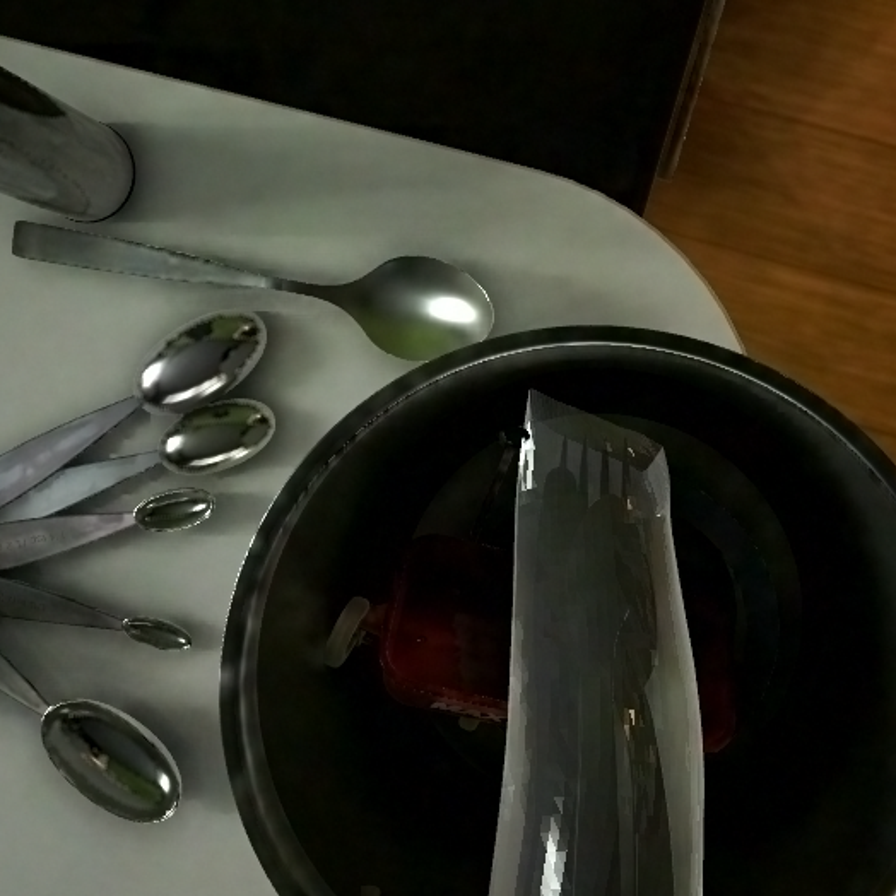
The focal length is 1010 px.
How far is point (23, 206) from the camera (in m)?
0.330
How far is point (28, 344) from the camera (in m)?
0.333
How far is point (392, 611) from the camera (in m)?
0.264
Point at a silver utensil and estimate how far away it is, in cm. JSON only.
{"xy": [448, 308], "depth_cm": 31.6}
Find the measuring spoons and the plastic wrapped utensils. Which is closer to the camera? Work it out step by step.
Measuring spoons: at (98, 751), depth ≈ 34.0 cm
Plastic wrapped utensils: at (573, 768), depth ≈ 22.5 cm
Compare the depths: 22.5 < 34.0
Closer: plastic wrapped utensils
